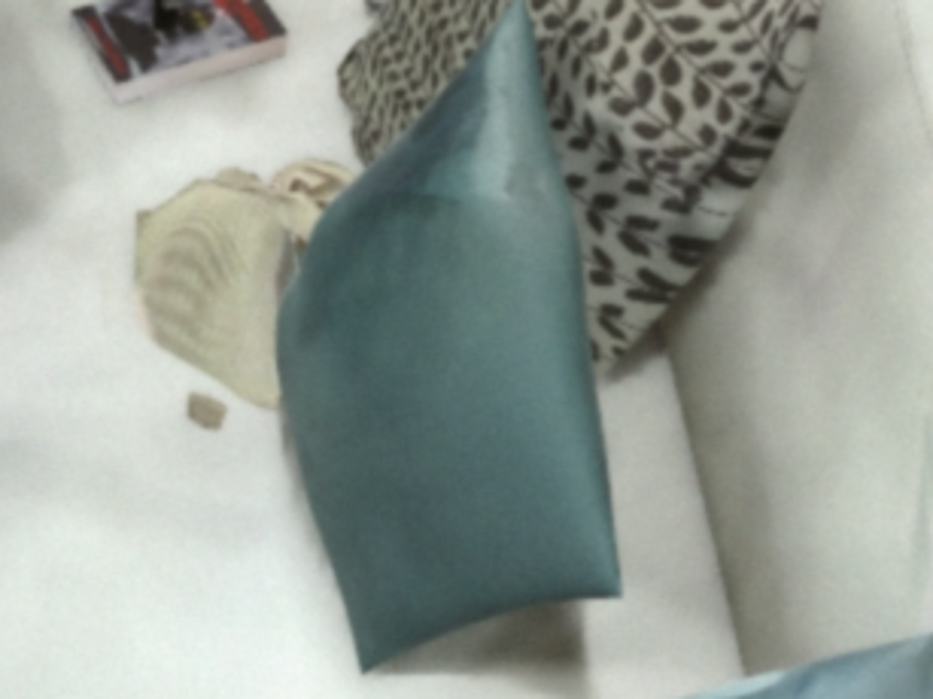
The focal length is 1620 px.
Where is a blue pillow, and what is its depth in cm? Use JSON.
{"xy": [448, 284], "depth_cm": 105.8}
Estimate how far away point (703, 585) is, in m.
1.263
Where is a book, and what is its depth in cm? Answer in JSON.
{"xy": [196, 50], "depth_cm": 148.7}
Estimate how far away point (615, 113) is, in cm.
112.4
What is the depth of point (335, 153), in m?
1.472
